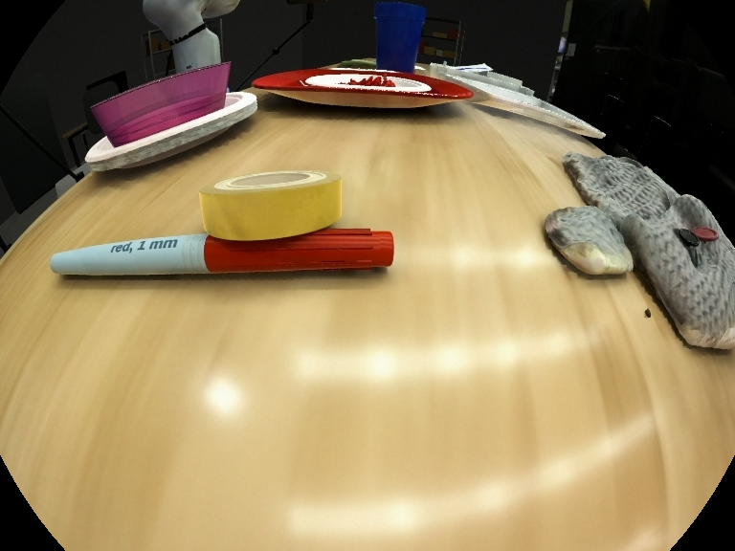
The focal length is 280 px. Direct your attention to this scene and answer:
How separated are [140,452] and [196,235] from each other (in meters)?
0.06

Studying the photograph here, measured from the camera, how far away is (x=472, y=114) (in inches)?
10.81

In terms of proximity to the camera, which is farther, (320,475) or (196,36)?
(196,36)

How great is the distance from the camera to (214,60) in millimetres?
430

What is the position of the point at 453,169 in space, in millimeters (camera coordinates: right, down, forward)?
(47, -58, 144)

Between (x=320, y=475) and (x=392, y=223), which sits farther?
(x=392, y=223)

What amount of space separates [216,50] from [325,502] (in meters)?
0.74

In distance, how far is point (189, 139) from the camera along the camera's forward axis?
0.446 ft

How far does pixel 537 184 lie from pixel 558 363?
0.419 feet

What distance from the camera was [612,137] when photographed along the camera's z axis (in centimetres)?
65.3

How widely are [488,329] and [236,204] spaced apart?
0.241 feet

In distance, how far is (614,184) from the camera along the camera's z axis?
0.14 meters

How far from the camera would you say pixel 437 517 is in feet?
0.13

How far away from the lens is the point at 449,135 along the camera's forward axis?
0.19 metres

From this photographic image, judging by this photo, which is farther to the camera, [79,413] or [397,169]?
[397,169]

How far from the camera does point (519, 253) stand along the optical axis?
96mm

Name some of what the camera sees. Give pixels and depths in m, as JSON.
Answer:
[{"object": "white plate", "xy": [141, 153], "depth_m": 0.120}, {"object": "white box lid", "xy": [506, 99], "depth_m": 0.278}, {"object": "blue cup", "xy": [402, 48], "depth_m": 0.353}, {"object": "marker pen", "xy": [160, 253], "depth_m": 0.069}]

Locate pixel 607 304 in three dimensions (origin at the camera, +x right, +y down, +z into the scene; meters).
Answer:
(0.091, 0.011, 0.080)
